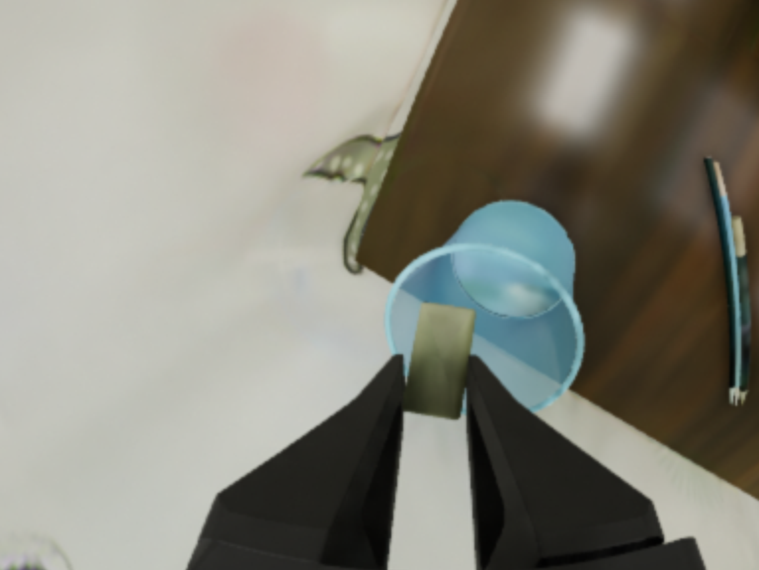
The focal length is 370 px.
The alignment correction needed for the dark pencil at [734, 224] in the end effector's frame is 176 mm to the right and 32 mm up.
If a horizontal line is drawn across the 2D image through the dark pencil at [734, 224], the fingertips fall below it.
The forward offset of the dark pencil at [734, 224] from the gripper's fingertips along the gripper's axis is 78 mm.
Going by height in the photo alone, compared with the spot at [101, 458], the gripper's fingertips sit higher.
